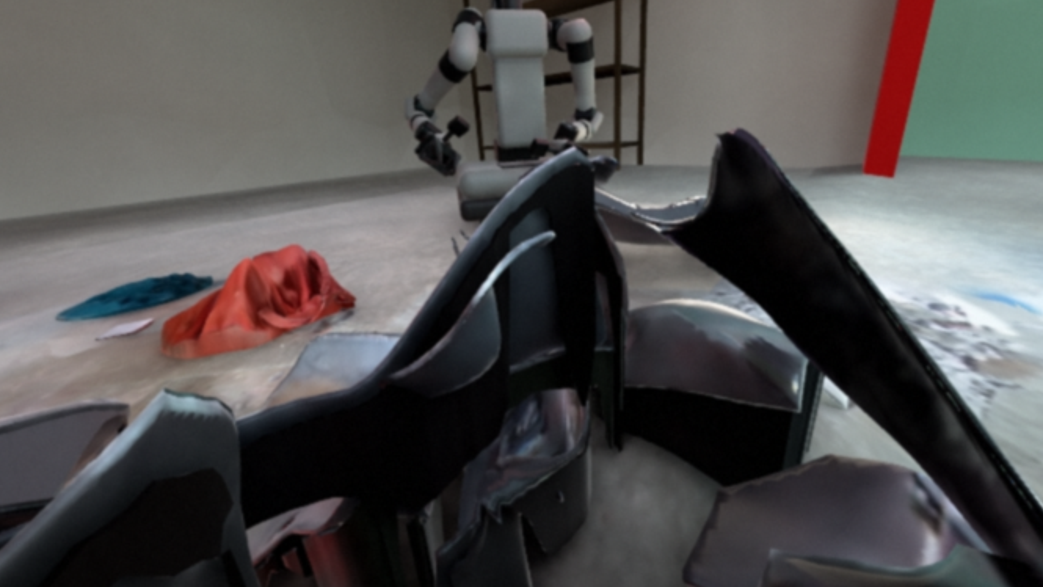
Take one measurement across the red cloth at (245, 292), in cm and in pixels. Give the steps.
Physical span ~ 12.8 cm
Edge pixels: (235, 267), (266, 341)
Span in the image = sqrt((266 - 235)**2 + (341 - 267)**2) = 80 px
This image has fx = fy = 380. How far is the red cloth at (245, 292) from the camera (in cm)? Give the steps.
Depth = focal length * physical span / span in the image = 380 * 12.8 / 80 = 60.8 cm
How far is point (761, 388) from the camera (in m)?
0.264
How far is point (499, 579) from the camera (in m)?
0.223
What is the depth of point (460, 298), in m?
0.197
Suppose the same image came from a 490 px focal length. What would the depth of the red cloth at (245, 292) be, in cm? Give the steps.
Depth = focal length * physical span / span in the image = 490 * 12.8 / 80 = 78.4 cm
